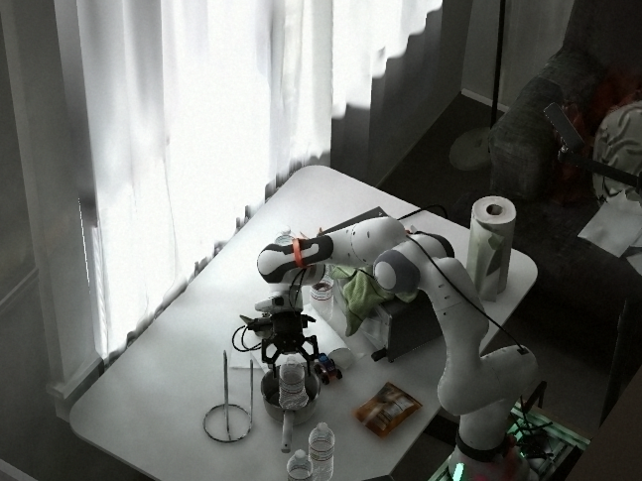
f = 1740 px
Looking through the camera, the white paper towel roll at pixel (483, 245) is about 4.64 metres away.
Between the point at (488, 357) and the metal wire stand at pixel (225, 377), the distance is 0.68 metres.
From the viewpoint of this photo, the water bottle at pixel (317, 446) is 4.23 metres away.
